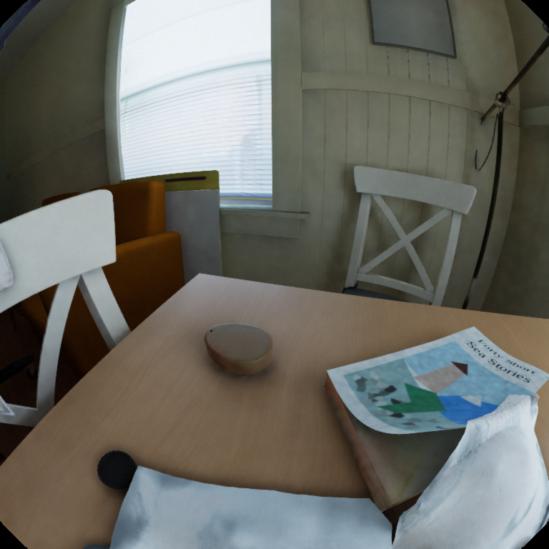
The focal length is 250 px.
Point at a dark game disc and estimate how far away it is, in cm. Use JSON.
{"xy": [118, 477], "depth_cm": 11.6}
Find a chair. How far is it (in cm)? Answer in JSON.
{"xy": [57, 253], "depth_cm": 22.0}
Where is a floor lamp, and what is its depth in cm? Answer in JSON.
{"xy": [500, 99], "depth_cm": 42.1}
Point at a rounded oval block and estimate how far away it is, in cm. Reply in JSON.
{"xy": [224, 349], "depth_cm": 22.1}
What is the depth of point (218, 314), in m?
0.315
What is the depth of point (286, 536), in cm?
8.4
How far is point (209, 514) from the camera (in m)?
0.096
